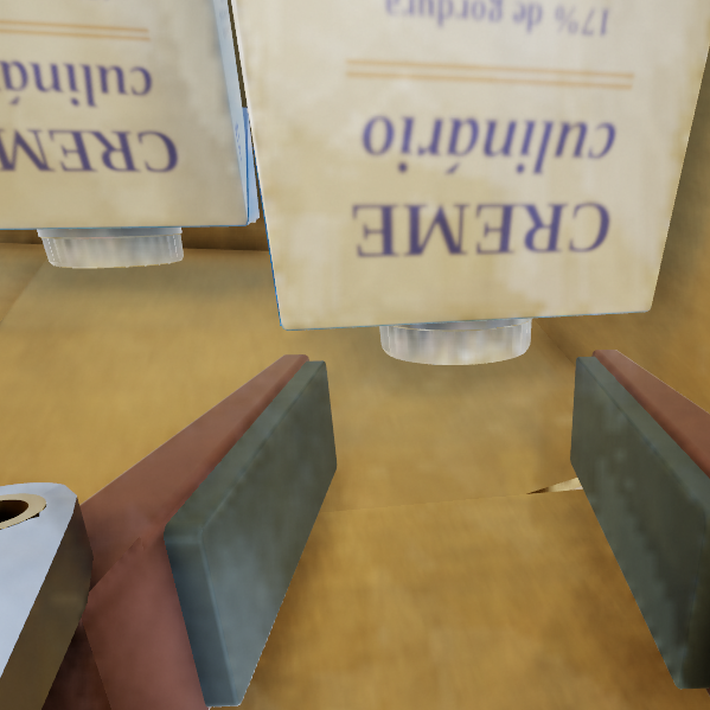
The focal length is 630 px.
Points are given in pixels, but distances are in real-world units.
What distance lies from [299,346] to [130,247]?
48mm

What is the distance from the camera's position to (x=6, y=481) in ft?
0.43

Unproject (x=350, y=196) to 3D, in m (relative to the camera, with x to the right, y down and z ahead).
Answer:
(0.001, -0.024, 0.112)

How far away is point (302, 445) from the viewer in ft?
0.29

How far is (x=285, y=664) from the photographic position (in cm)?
8.6

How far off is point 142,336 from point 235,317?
0.088ft

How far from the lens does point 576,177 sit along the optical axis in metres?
0.11

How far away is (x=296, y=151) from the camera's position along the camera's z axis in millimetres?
109

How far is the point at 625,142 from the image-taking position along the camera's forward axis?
0.365 ft

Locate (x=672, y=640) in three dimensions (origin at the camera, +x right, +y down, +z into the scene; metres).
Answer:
(0.031, 0.028, 0.052)

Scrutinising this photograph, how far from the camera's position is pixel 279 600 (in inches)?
2.83

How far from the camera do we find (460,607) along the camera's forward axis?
9.3 centimetres

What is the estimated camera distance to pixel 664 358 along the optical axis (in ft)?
0.45

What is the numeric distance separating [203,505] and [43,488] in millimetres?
13

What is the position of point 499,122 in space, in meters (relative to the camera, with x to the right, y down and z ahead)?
(0.025, -0.035, 0.108)
